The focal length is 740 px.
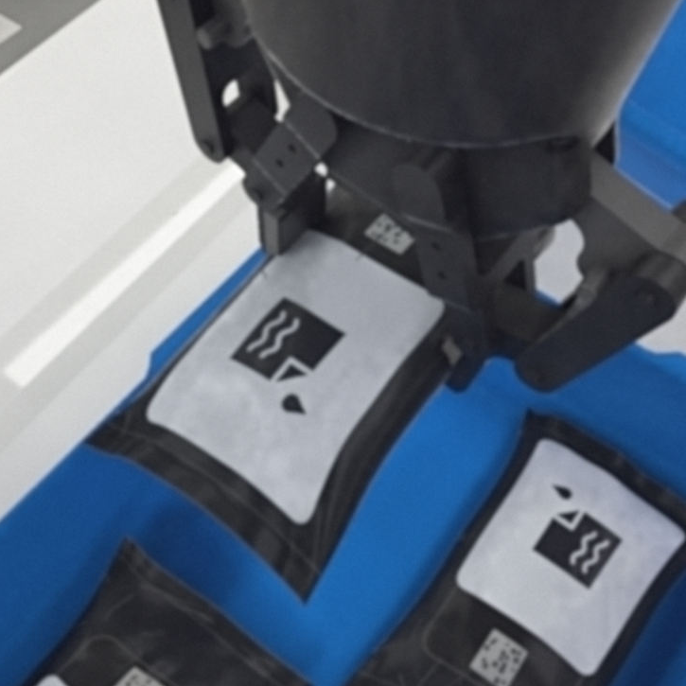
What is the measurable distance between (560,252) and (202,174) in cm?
20.9

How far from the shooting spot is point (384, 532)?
31.3cm

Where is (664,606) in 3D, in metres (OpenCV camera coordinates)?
(0.126, 0.103, 0.290)

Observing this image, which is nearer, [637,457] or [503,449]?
[637,457]

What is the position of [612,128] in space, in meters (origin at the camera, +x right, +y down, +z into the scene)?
(0.050, -0.040, 0.139)

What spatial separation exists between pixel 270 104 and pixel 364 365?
3.13 inches

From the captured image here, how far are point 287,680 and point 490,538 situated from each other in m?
0.09

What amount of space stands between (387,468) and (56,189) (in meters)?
0.26

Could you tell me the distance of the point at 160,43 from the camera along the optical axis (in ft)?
1.65

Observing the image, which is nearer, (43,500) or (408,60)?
(408,60)

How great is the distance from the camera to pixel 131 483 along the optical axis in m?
0.29

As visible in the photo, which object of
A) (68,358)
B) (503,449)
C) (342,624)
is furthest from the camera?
(68,358)

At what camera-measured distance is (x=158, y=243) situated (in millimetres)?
410

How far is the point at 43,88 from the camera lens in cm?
48.6

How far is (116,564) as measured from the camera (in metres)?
0.28

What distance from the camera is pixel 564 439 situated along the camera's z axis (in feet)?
1.01

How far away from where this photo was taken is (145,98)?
1.554 feet
